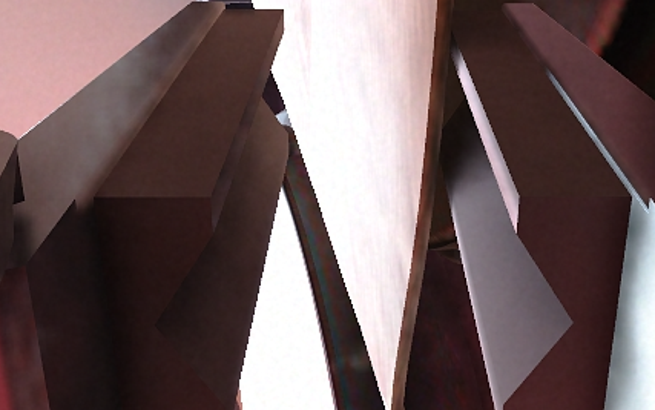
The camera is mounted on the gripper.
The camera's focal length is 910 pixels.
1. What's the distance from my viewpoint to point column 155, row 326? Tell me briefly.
Approximately 64 mm.
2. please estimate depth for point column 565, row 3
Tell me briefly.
Roughly 142 mm from the viewpoint.
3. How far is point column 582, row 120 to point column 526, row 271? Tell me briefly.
About 13 mm.
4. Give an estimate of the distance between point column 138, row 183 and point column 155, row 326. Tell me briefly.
The distance is about 10 mm.
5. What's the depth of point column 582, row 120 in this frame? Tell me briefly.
Roughly 72 mm from the viewpoint.
